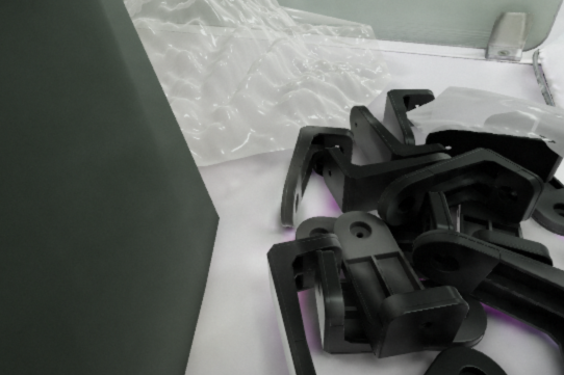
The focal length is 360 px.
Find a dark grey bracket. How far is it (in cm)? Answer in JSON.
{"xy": [405, 300], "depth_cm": 14.7}
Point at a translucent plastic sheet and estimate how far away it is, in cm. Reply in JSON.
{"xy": [447, 107], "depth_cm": 28.2}
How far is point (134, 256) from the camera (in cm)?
14.9
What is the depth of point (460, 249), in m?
0.176
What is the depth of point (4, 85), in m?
0.096
